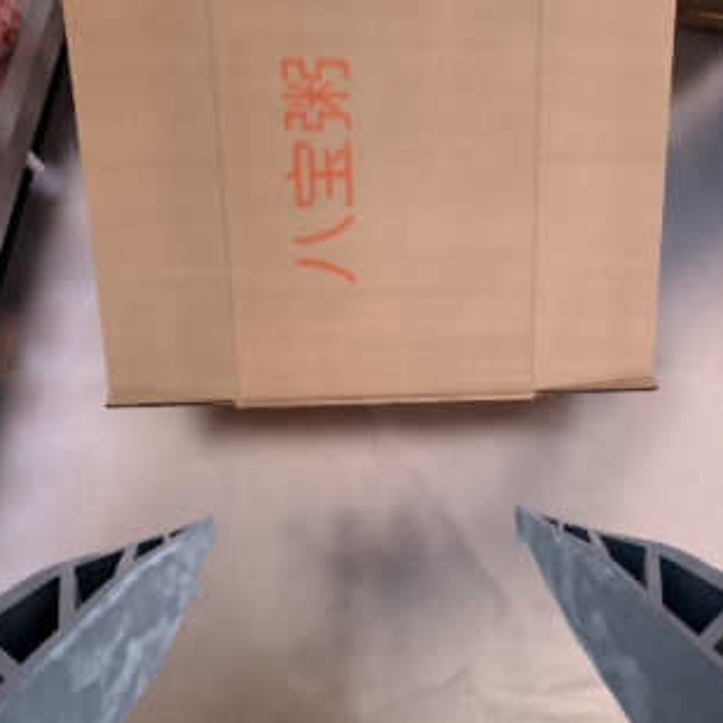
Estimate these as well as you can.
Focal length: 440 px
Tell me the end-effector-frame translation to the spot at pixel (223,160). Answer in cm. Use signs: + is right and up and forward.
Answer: [-6.1, 12.7, 10.1]
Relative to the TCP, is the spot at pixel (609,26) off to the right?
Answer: Yes
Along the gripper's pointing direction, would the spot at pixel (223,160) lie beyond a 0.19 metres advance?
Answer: No
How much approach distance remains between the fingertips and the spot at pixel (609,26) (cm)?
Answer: 10.6
